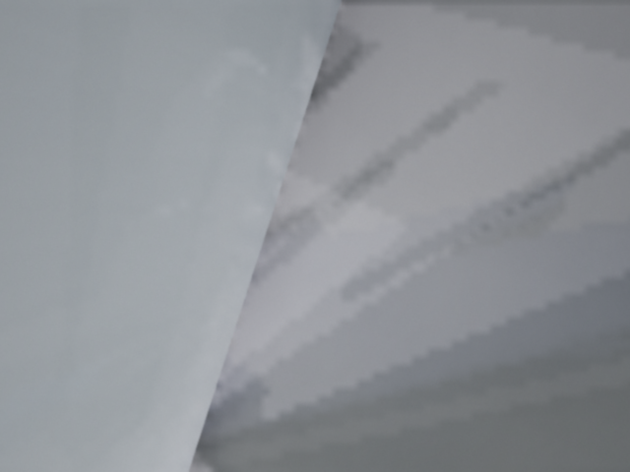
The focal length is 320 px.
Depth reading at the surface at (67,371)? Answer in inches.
6.3
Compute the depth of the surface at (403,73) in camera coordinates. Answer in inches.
8.6
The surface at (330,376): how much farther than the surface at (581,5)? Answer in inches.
4.4
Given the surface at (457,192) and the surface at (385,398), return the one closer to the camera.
surface at (457,192)
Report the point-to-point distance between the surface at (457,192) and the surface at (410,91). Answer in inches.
3.0
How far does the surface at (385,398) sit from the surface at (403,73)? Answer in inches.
10.1
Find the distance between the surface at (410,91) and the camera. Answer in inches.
8.6
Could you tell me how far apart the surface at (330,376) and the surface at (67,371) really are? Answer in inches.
7.6
